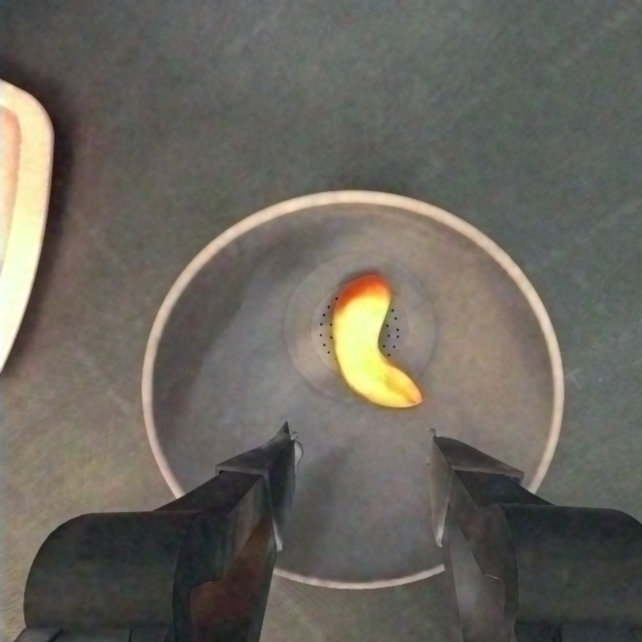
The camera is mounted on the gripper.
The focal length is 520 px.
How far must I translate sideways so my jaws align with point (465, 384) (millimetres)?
right: 43 millimetres
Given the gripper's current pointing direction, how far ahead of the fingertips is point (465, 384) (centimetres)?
about 8.5 centimetres
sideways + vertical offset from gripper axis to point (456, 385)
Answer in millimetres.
right: 40 millimetres and down: 11 millimetres
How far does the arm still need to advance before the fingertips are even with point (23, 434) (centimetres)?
about 11.9 centimetres
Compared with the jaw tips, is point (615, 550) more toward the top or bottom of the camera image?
bottom
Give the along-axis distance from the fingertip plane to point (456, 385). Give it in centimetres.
about 9.1 centimetres
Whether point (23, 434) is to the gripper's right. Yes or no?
no
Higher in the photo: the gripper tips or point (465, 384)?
point (465, 384)
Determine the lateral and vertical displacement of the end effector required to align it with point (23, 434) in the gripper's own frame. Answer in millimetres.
left: 183 millimetres and down: 48 millimetres
